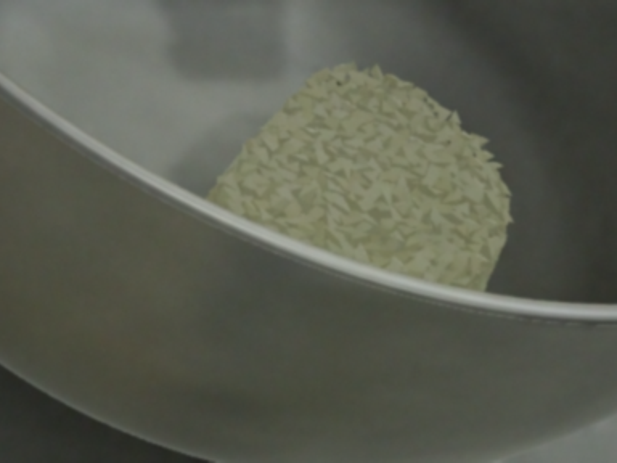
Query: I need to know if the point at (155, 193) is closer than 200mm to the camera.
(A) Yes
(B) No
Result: B
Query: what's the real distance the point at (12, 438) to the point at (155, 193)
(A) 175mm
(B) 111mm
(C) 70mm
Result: B
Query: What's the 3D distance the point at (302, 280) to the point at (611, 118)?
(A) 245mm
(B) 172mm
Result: B
